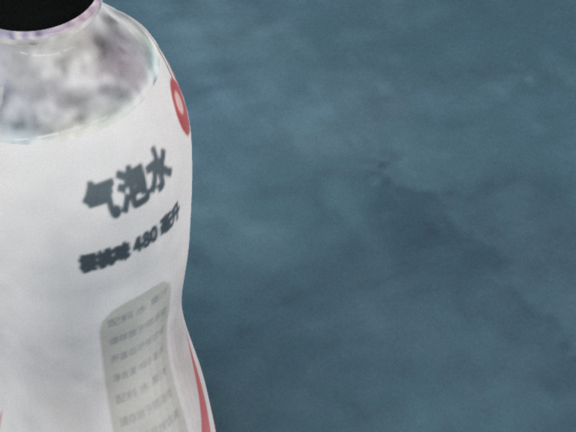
Q: The point at (274, 322) is how far from the camera in m? Reply in plain English.
A: The point at (274, 322) sits about 0.655 metres away.
Q: How far does the camera sit from the point at (75, 397) in m? Reply in plain English.
A: It's about 0.536 metres away.
Q: How far off is the point at (325, 236) from whoever took this picture in m? Reply in plain English.
A: About 0.684 metres from the camera.
Q: I need the actual distance from the point at (75, 397) to the point at (427, 385), not the on-screen one. Measure in m. Reply in plain English.
A: Around 0.138 metres, point to point.
Q: how far apart the point at (18, 22) and the point at (469, 258)
Measure in m. Reply in plain English.
A: Best guess: 0.246 metres.
Q: Can you estimate how far the point at (274, 322) is from the point at (426, 176) in m? Reply in plain English.
A: approx 0.085 metres
Q: What's the depth to the point at (426, 176) in m? Reply in plain English.
A: 0.703 metres from the camera.
